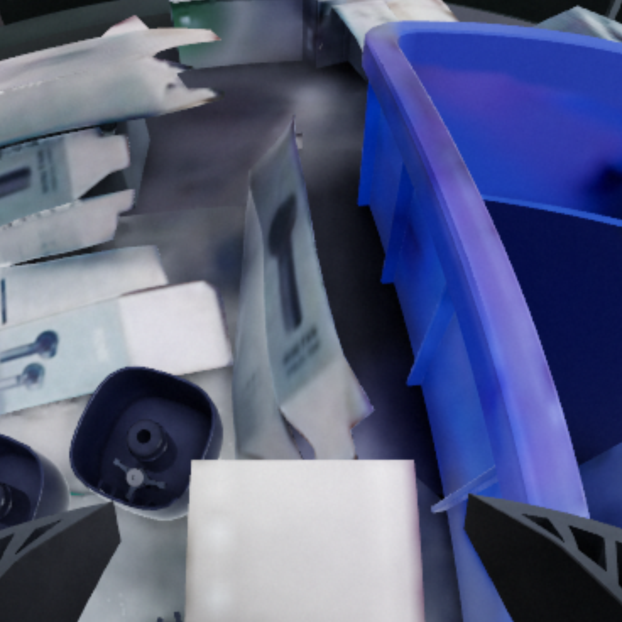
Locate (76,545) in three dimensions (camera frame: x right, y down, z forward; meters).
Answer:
(-0.050, 0.047, 0.088)

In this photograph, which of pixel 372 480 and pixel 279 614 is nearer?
pixel 279 614

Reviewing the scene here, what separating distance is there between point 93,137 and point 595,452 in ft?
1.451

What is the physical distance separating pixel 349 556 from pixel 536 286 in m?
0.293

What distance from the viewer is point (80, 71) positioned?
0.366 metres

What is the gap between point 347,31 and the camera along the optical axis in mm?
572

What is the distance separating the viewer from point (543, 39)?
0.312m

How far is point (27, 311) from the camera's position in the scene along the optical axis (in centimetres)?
36.5

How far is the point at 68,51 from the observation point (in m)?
0.376

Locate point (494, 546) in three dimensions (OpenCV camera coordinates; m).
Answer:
(0.041, 0.050, 0.096)

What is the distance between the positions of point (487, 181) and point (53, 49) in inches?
16.40

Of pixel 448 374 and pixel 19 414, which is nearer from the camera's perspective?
pixel 448 374

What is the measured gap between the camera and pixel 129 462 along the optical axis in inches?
12.04

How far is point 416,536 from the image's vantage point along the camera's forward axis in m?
0.128

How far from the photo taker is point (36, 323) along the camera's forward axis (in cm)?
34.8

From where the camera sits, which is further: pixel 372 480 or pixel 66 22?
pixel 66 22

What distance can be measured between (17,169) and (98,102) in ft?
0.288

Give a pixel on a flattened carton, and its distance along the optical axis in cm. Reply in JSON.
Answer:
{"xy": [321, 394], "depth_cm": 24.8}
